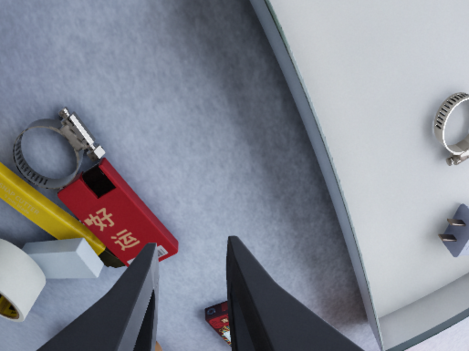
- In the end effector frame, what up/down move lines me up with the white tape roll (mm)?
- down: 69 mm
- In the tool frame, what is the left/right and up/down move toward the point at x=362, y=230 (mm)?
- right: 105 mm, then down: 59 mm
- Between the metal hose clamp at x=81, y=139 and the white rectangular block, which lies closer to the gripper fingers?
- the metal hose clamp
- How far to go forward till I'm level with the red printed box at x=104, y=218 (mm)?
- about 65 mm
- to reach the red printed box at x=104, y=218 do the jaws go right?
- no
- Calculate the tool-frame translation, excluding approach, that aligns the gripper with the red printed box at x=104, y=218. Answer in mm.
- left: 48 mm, then down: 37 mm
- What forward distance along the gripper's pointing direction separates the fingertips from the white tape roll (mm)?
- about 31 mm
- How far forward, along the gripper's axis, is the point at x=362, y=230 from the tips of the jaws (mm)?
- about 74 mm
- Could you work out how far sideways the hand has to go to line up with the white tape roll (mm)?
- left: 103 mm
